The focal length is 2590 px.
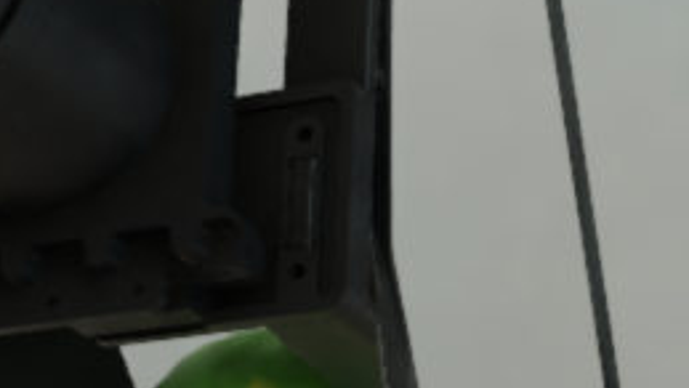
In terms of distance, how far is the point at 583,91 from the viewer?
5.409 ft

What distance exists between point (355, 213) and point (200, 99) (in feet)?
0.127

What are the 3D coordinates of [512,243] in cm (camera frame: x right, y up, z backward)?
(10.8, -3.2, -167.7)

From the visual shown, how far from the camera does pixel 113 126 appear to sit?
20.15 inches

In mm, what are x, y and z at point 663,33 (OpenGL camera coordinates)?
(200, 101, -1628)

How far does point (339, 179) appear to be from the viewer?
1.702 feet

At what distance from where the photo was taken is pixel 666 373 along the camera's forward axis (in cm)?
165.6

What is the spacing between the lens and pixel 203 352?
0.593 metres

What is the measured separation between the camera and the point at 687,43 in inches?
63.93

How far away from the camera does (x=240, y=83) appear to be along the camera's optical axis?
1.722m

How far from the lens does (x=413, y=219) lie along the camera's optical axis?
5.565 ft

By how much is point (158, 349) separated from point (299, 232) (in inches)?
49.53

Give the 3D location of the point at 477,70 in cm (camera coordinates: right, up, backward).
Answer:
(8.6, 8.0, -166.9)

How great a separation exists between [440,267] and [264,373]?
3.675ft

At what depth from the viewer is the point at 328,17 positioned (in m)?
0.543
